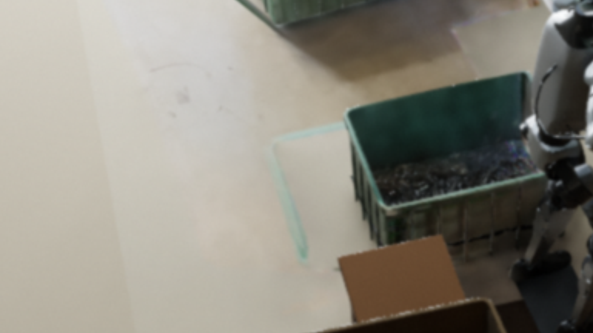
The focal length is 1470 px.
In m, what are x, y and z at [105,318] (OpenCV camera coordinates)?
(-0.588, 0.467, 4.551)

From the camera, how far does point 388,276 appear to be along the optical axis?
401.4cm

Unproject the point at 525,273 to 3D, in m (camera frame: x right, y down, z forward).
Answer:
(0.703, 0.328, 4.505)

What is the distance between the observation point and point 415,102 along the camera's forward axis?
465.2cm

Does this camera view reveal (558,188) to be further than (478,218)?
No

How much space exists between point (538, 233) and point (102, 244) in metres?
1.393

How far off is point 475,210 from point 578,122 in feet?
2.356

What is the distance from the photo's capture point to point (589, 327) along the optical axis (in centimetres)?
433.5

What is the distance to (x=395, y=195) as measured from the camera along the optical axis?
15.560 ft

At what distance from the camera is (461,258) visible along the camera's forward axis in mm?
4593

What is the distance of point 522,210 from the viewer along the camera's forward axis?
4.489 meters

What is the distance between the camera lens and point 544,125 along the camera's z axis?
383.7 cm

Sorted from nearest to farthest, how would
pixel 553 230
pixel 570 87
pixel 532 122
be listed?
pixel 570 87, pixel 532 122, pixel 553 230

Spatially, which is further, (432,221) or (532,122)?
(432,221)

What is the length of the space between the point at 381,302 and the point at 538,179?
0.728m

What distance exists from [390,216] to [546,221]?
0.462m

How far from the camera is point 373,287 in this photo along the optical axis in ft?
13.099

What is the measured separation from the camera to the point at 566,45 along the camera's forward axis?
12.013 feet

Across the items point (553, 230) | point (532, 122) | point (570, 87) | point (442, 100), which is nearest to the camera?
point (570, 87)

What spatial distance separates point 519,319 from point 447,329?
794 millimetres

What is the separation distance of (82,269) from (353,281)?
107.6cm

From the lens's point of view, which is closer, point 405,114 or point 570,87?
point 570,87

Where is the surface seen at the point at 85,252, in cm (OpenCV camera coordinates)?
(-67.6, 27.4, 473.8)
